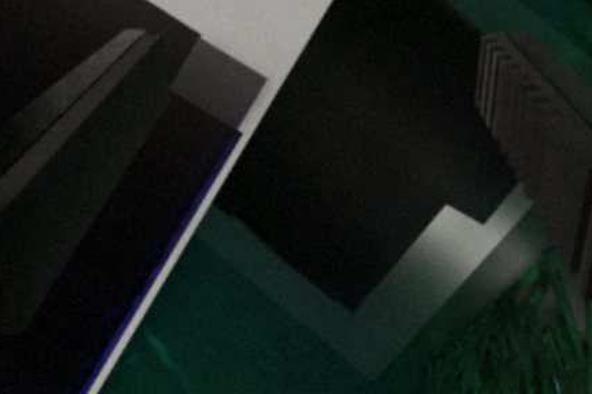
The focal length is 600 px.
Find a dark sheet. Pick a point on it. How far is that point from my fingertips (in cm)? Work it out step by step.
Where the fingertips would meet: at (325, 67), depth ≈ 10.0 cm
Dark sheet: at (390, 133), depth ≈ 18.9 cm
Ahead = object depth - fingertip depth = 18.9 - 10.0 = 8.9 cm
Right of the fingertips ≈ 1.8 cm
Down from the fingertips ≈ 1.5 cm
Total distance = √(ahead² + right² + down²) = √(8.9² + 1.8² + 1.5²) = 9.2 cm
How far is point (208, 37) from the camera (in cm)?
18.9
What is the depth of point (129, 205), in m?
0.193
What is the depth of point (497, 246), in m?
0.192
